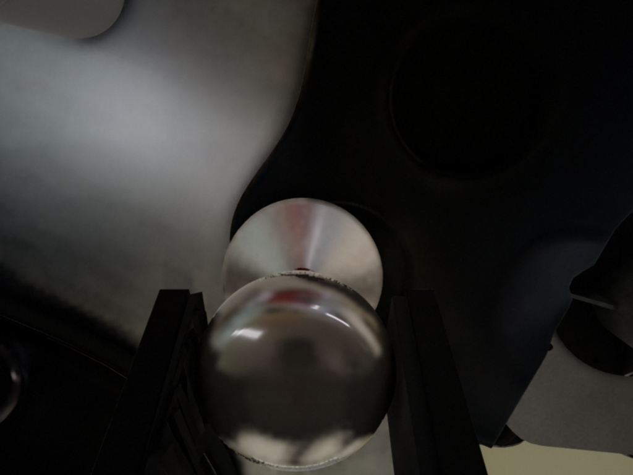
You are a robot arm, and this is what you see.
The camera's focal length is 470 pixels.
Hey, which is nearer the camera, the point at <204, 199> or the silver coffee tamper seen at <334, 359>? Answer in a sentence.
It's the silver coffee tamper seen at <334, 359>.
Hey, which is nearer the camera, the point at <188, 139> or the point at <452, 399>? Answer in a sentence.
It's the point at <452, 399>.
Hey, which is nearer the camera, the point at <316, 161> or the point at <581, 398>? Answer in a sentence.
It's the point at <316, 161>.
Is the point at <491, 109> less than 3 inches from the camera? (Y/N)
N
Let me know the depth of the point at <607, 175>. Tell me briefly.
Roughly 7.3 inches from the viewpoint.
